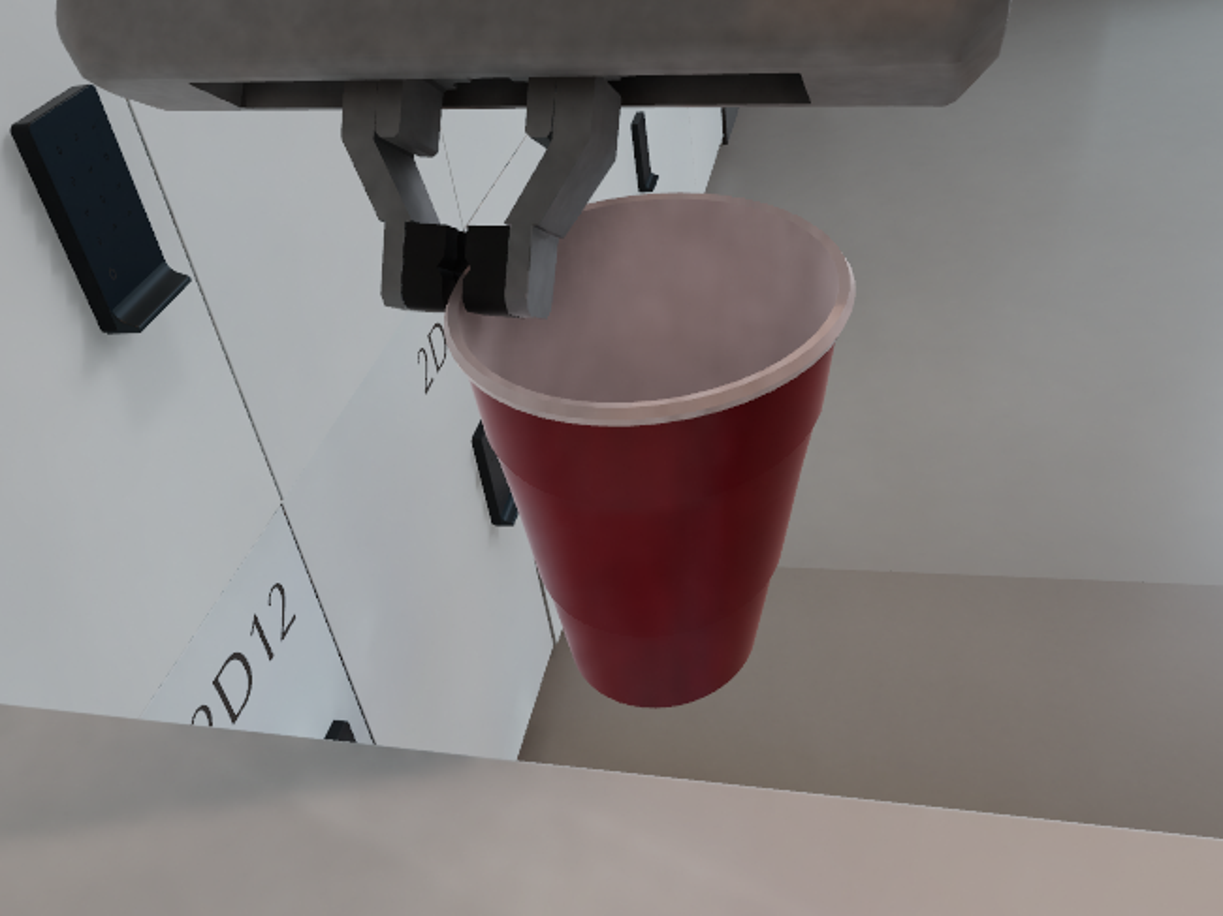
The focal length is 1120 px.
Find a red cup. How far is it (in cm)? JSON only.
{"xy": [589, 407], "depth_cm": 19.8}
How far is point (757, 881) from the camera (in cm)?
18.6
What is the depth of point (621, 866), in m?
0.193
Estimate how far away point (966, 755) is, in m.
1.086
